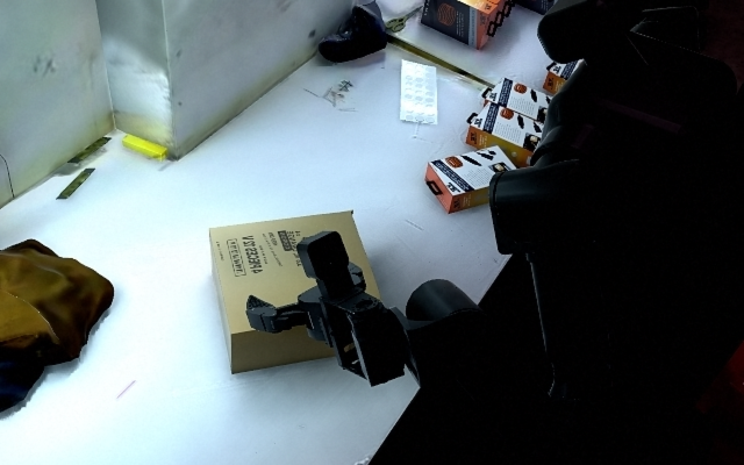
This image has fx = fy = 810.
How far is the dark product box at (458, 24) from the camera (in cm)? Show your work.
Actual span ≈ 18.1 cm
Endpoints: (424, 24), (497, 24)
Apparent span = 497 - 424 = 73 px
Distance = focal length · actual span / apparent span = 810 · 18.1 / 73 = 200.8 cm
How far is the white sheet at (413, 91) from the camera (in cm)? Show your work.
Actual span ≈ 8.3 cm
Endpoints: (401, 91), (437, 92)
Apparent span = √((437 - 401)² + (92 - 91)²) = 36 px
Distance = focal length · actual span / apparent span = 810 · 8.3 / 36 = 186.8 cm
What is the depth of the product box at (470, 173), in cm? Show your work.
Actual span ≈ 11.1 cm
Endpoints: (465, 153), (478, 205)
Apparent span = √((478 - 465)² + (205 - 153)²) = 54 px
Distance = focal length · actual span / apparent span = 810 · 11.1 / 54 = 166.5 cm
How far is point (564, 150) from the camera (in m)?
1.076
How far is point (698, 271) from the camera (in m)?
1.225
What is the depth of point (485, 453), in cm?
176.6
